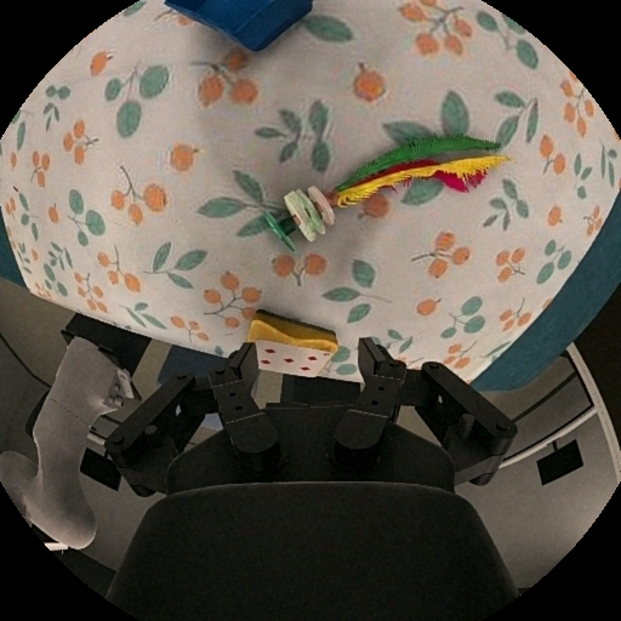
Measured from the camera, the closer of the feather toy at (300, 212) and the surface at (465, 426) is the surface at (465, 426).
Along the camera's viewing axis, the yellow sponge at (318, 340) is 25.6cm out.
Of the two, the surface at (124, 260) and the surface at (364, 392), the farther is the surface at (124, 260).
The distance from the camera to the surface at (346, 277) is 22.8cm.
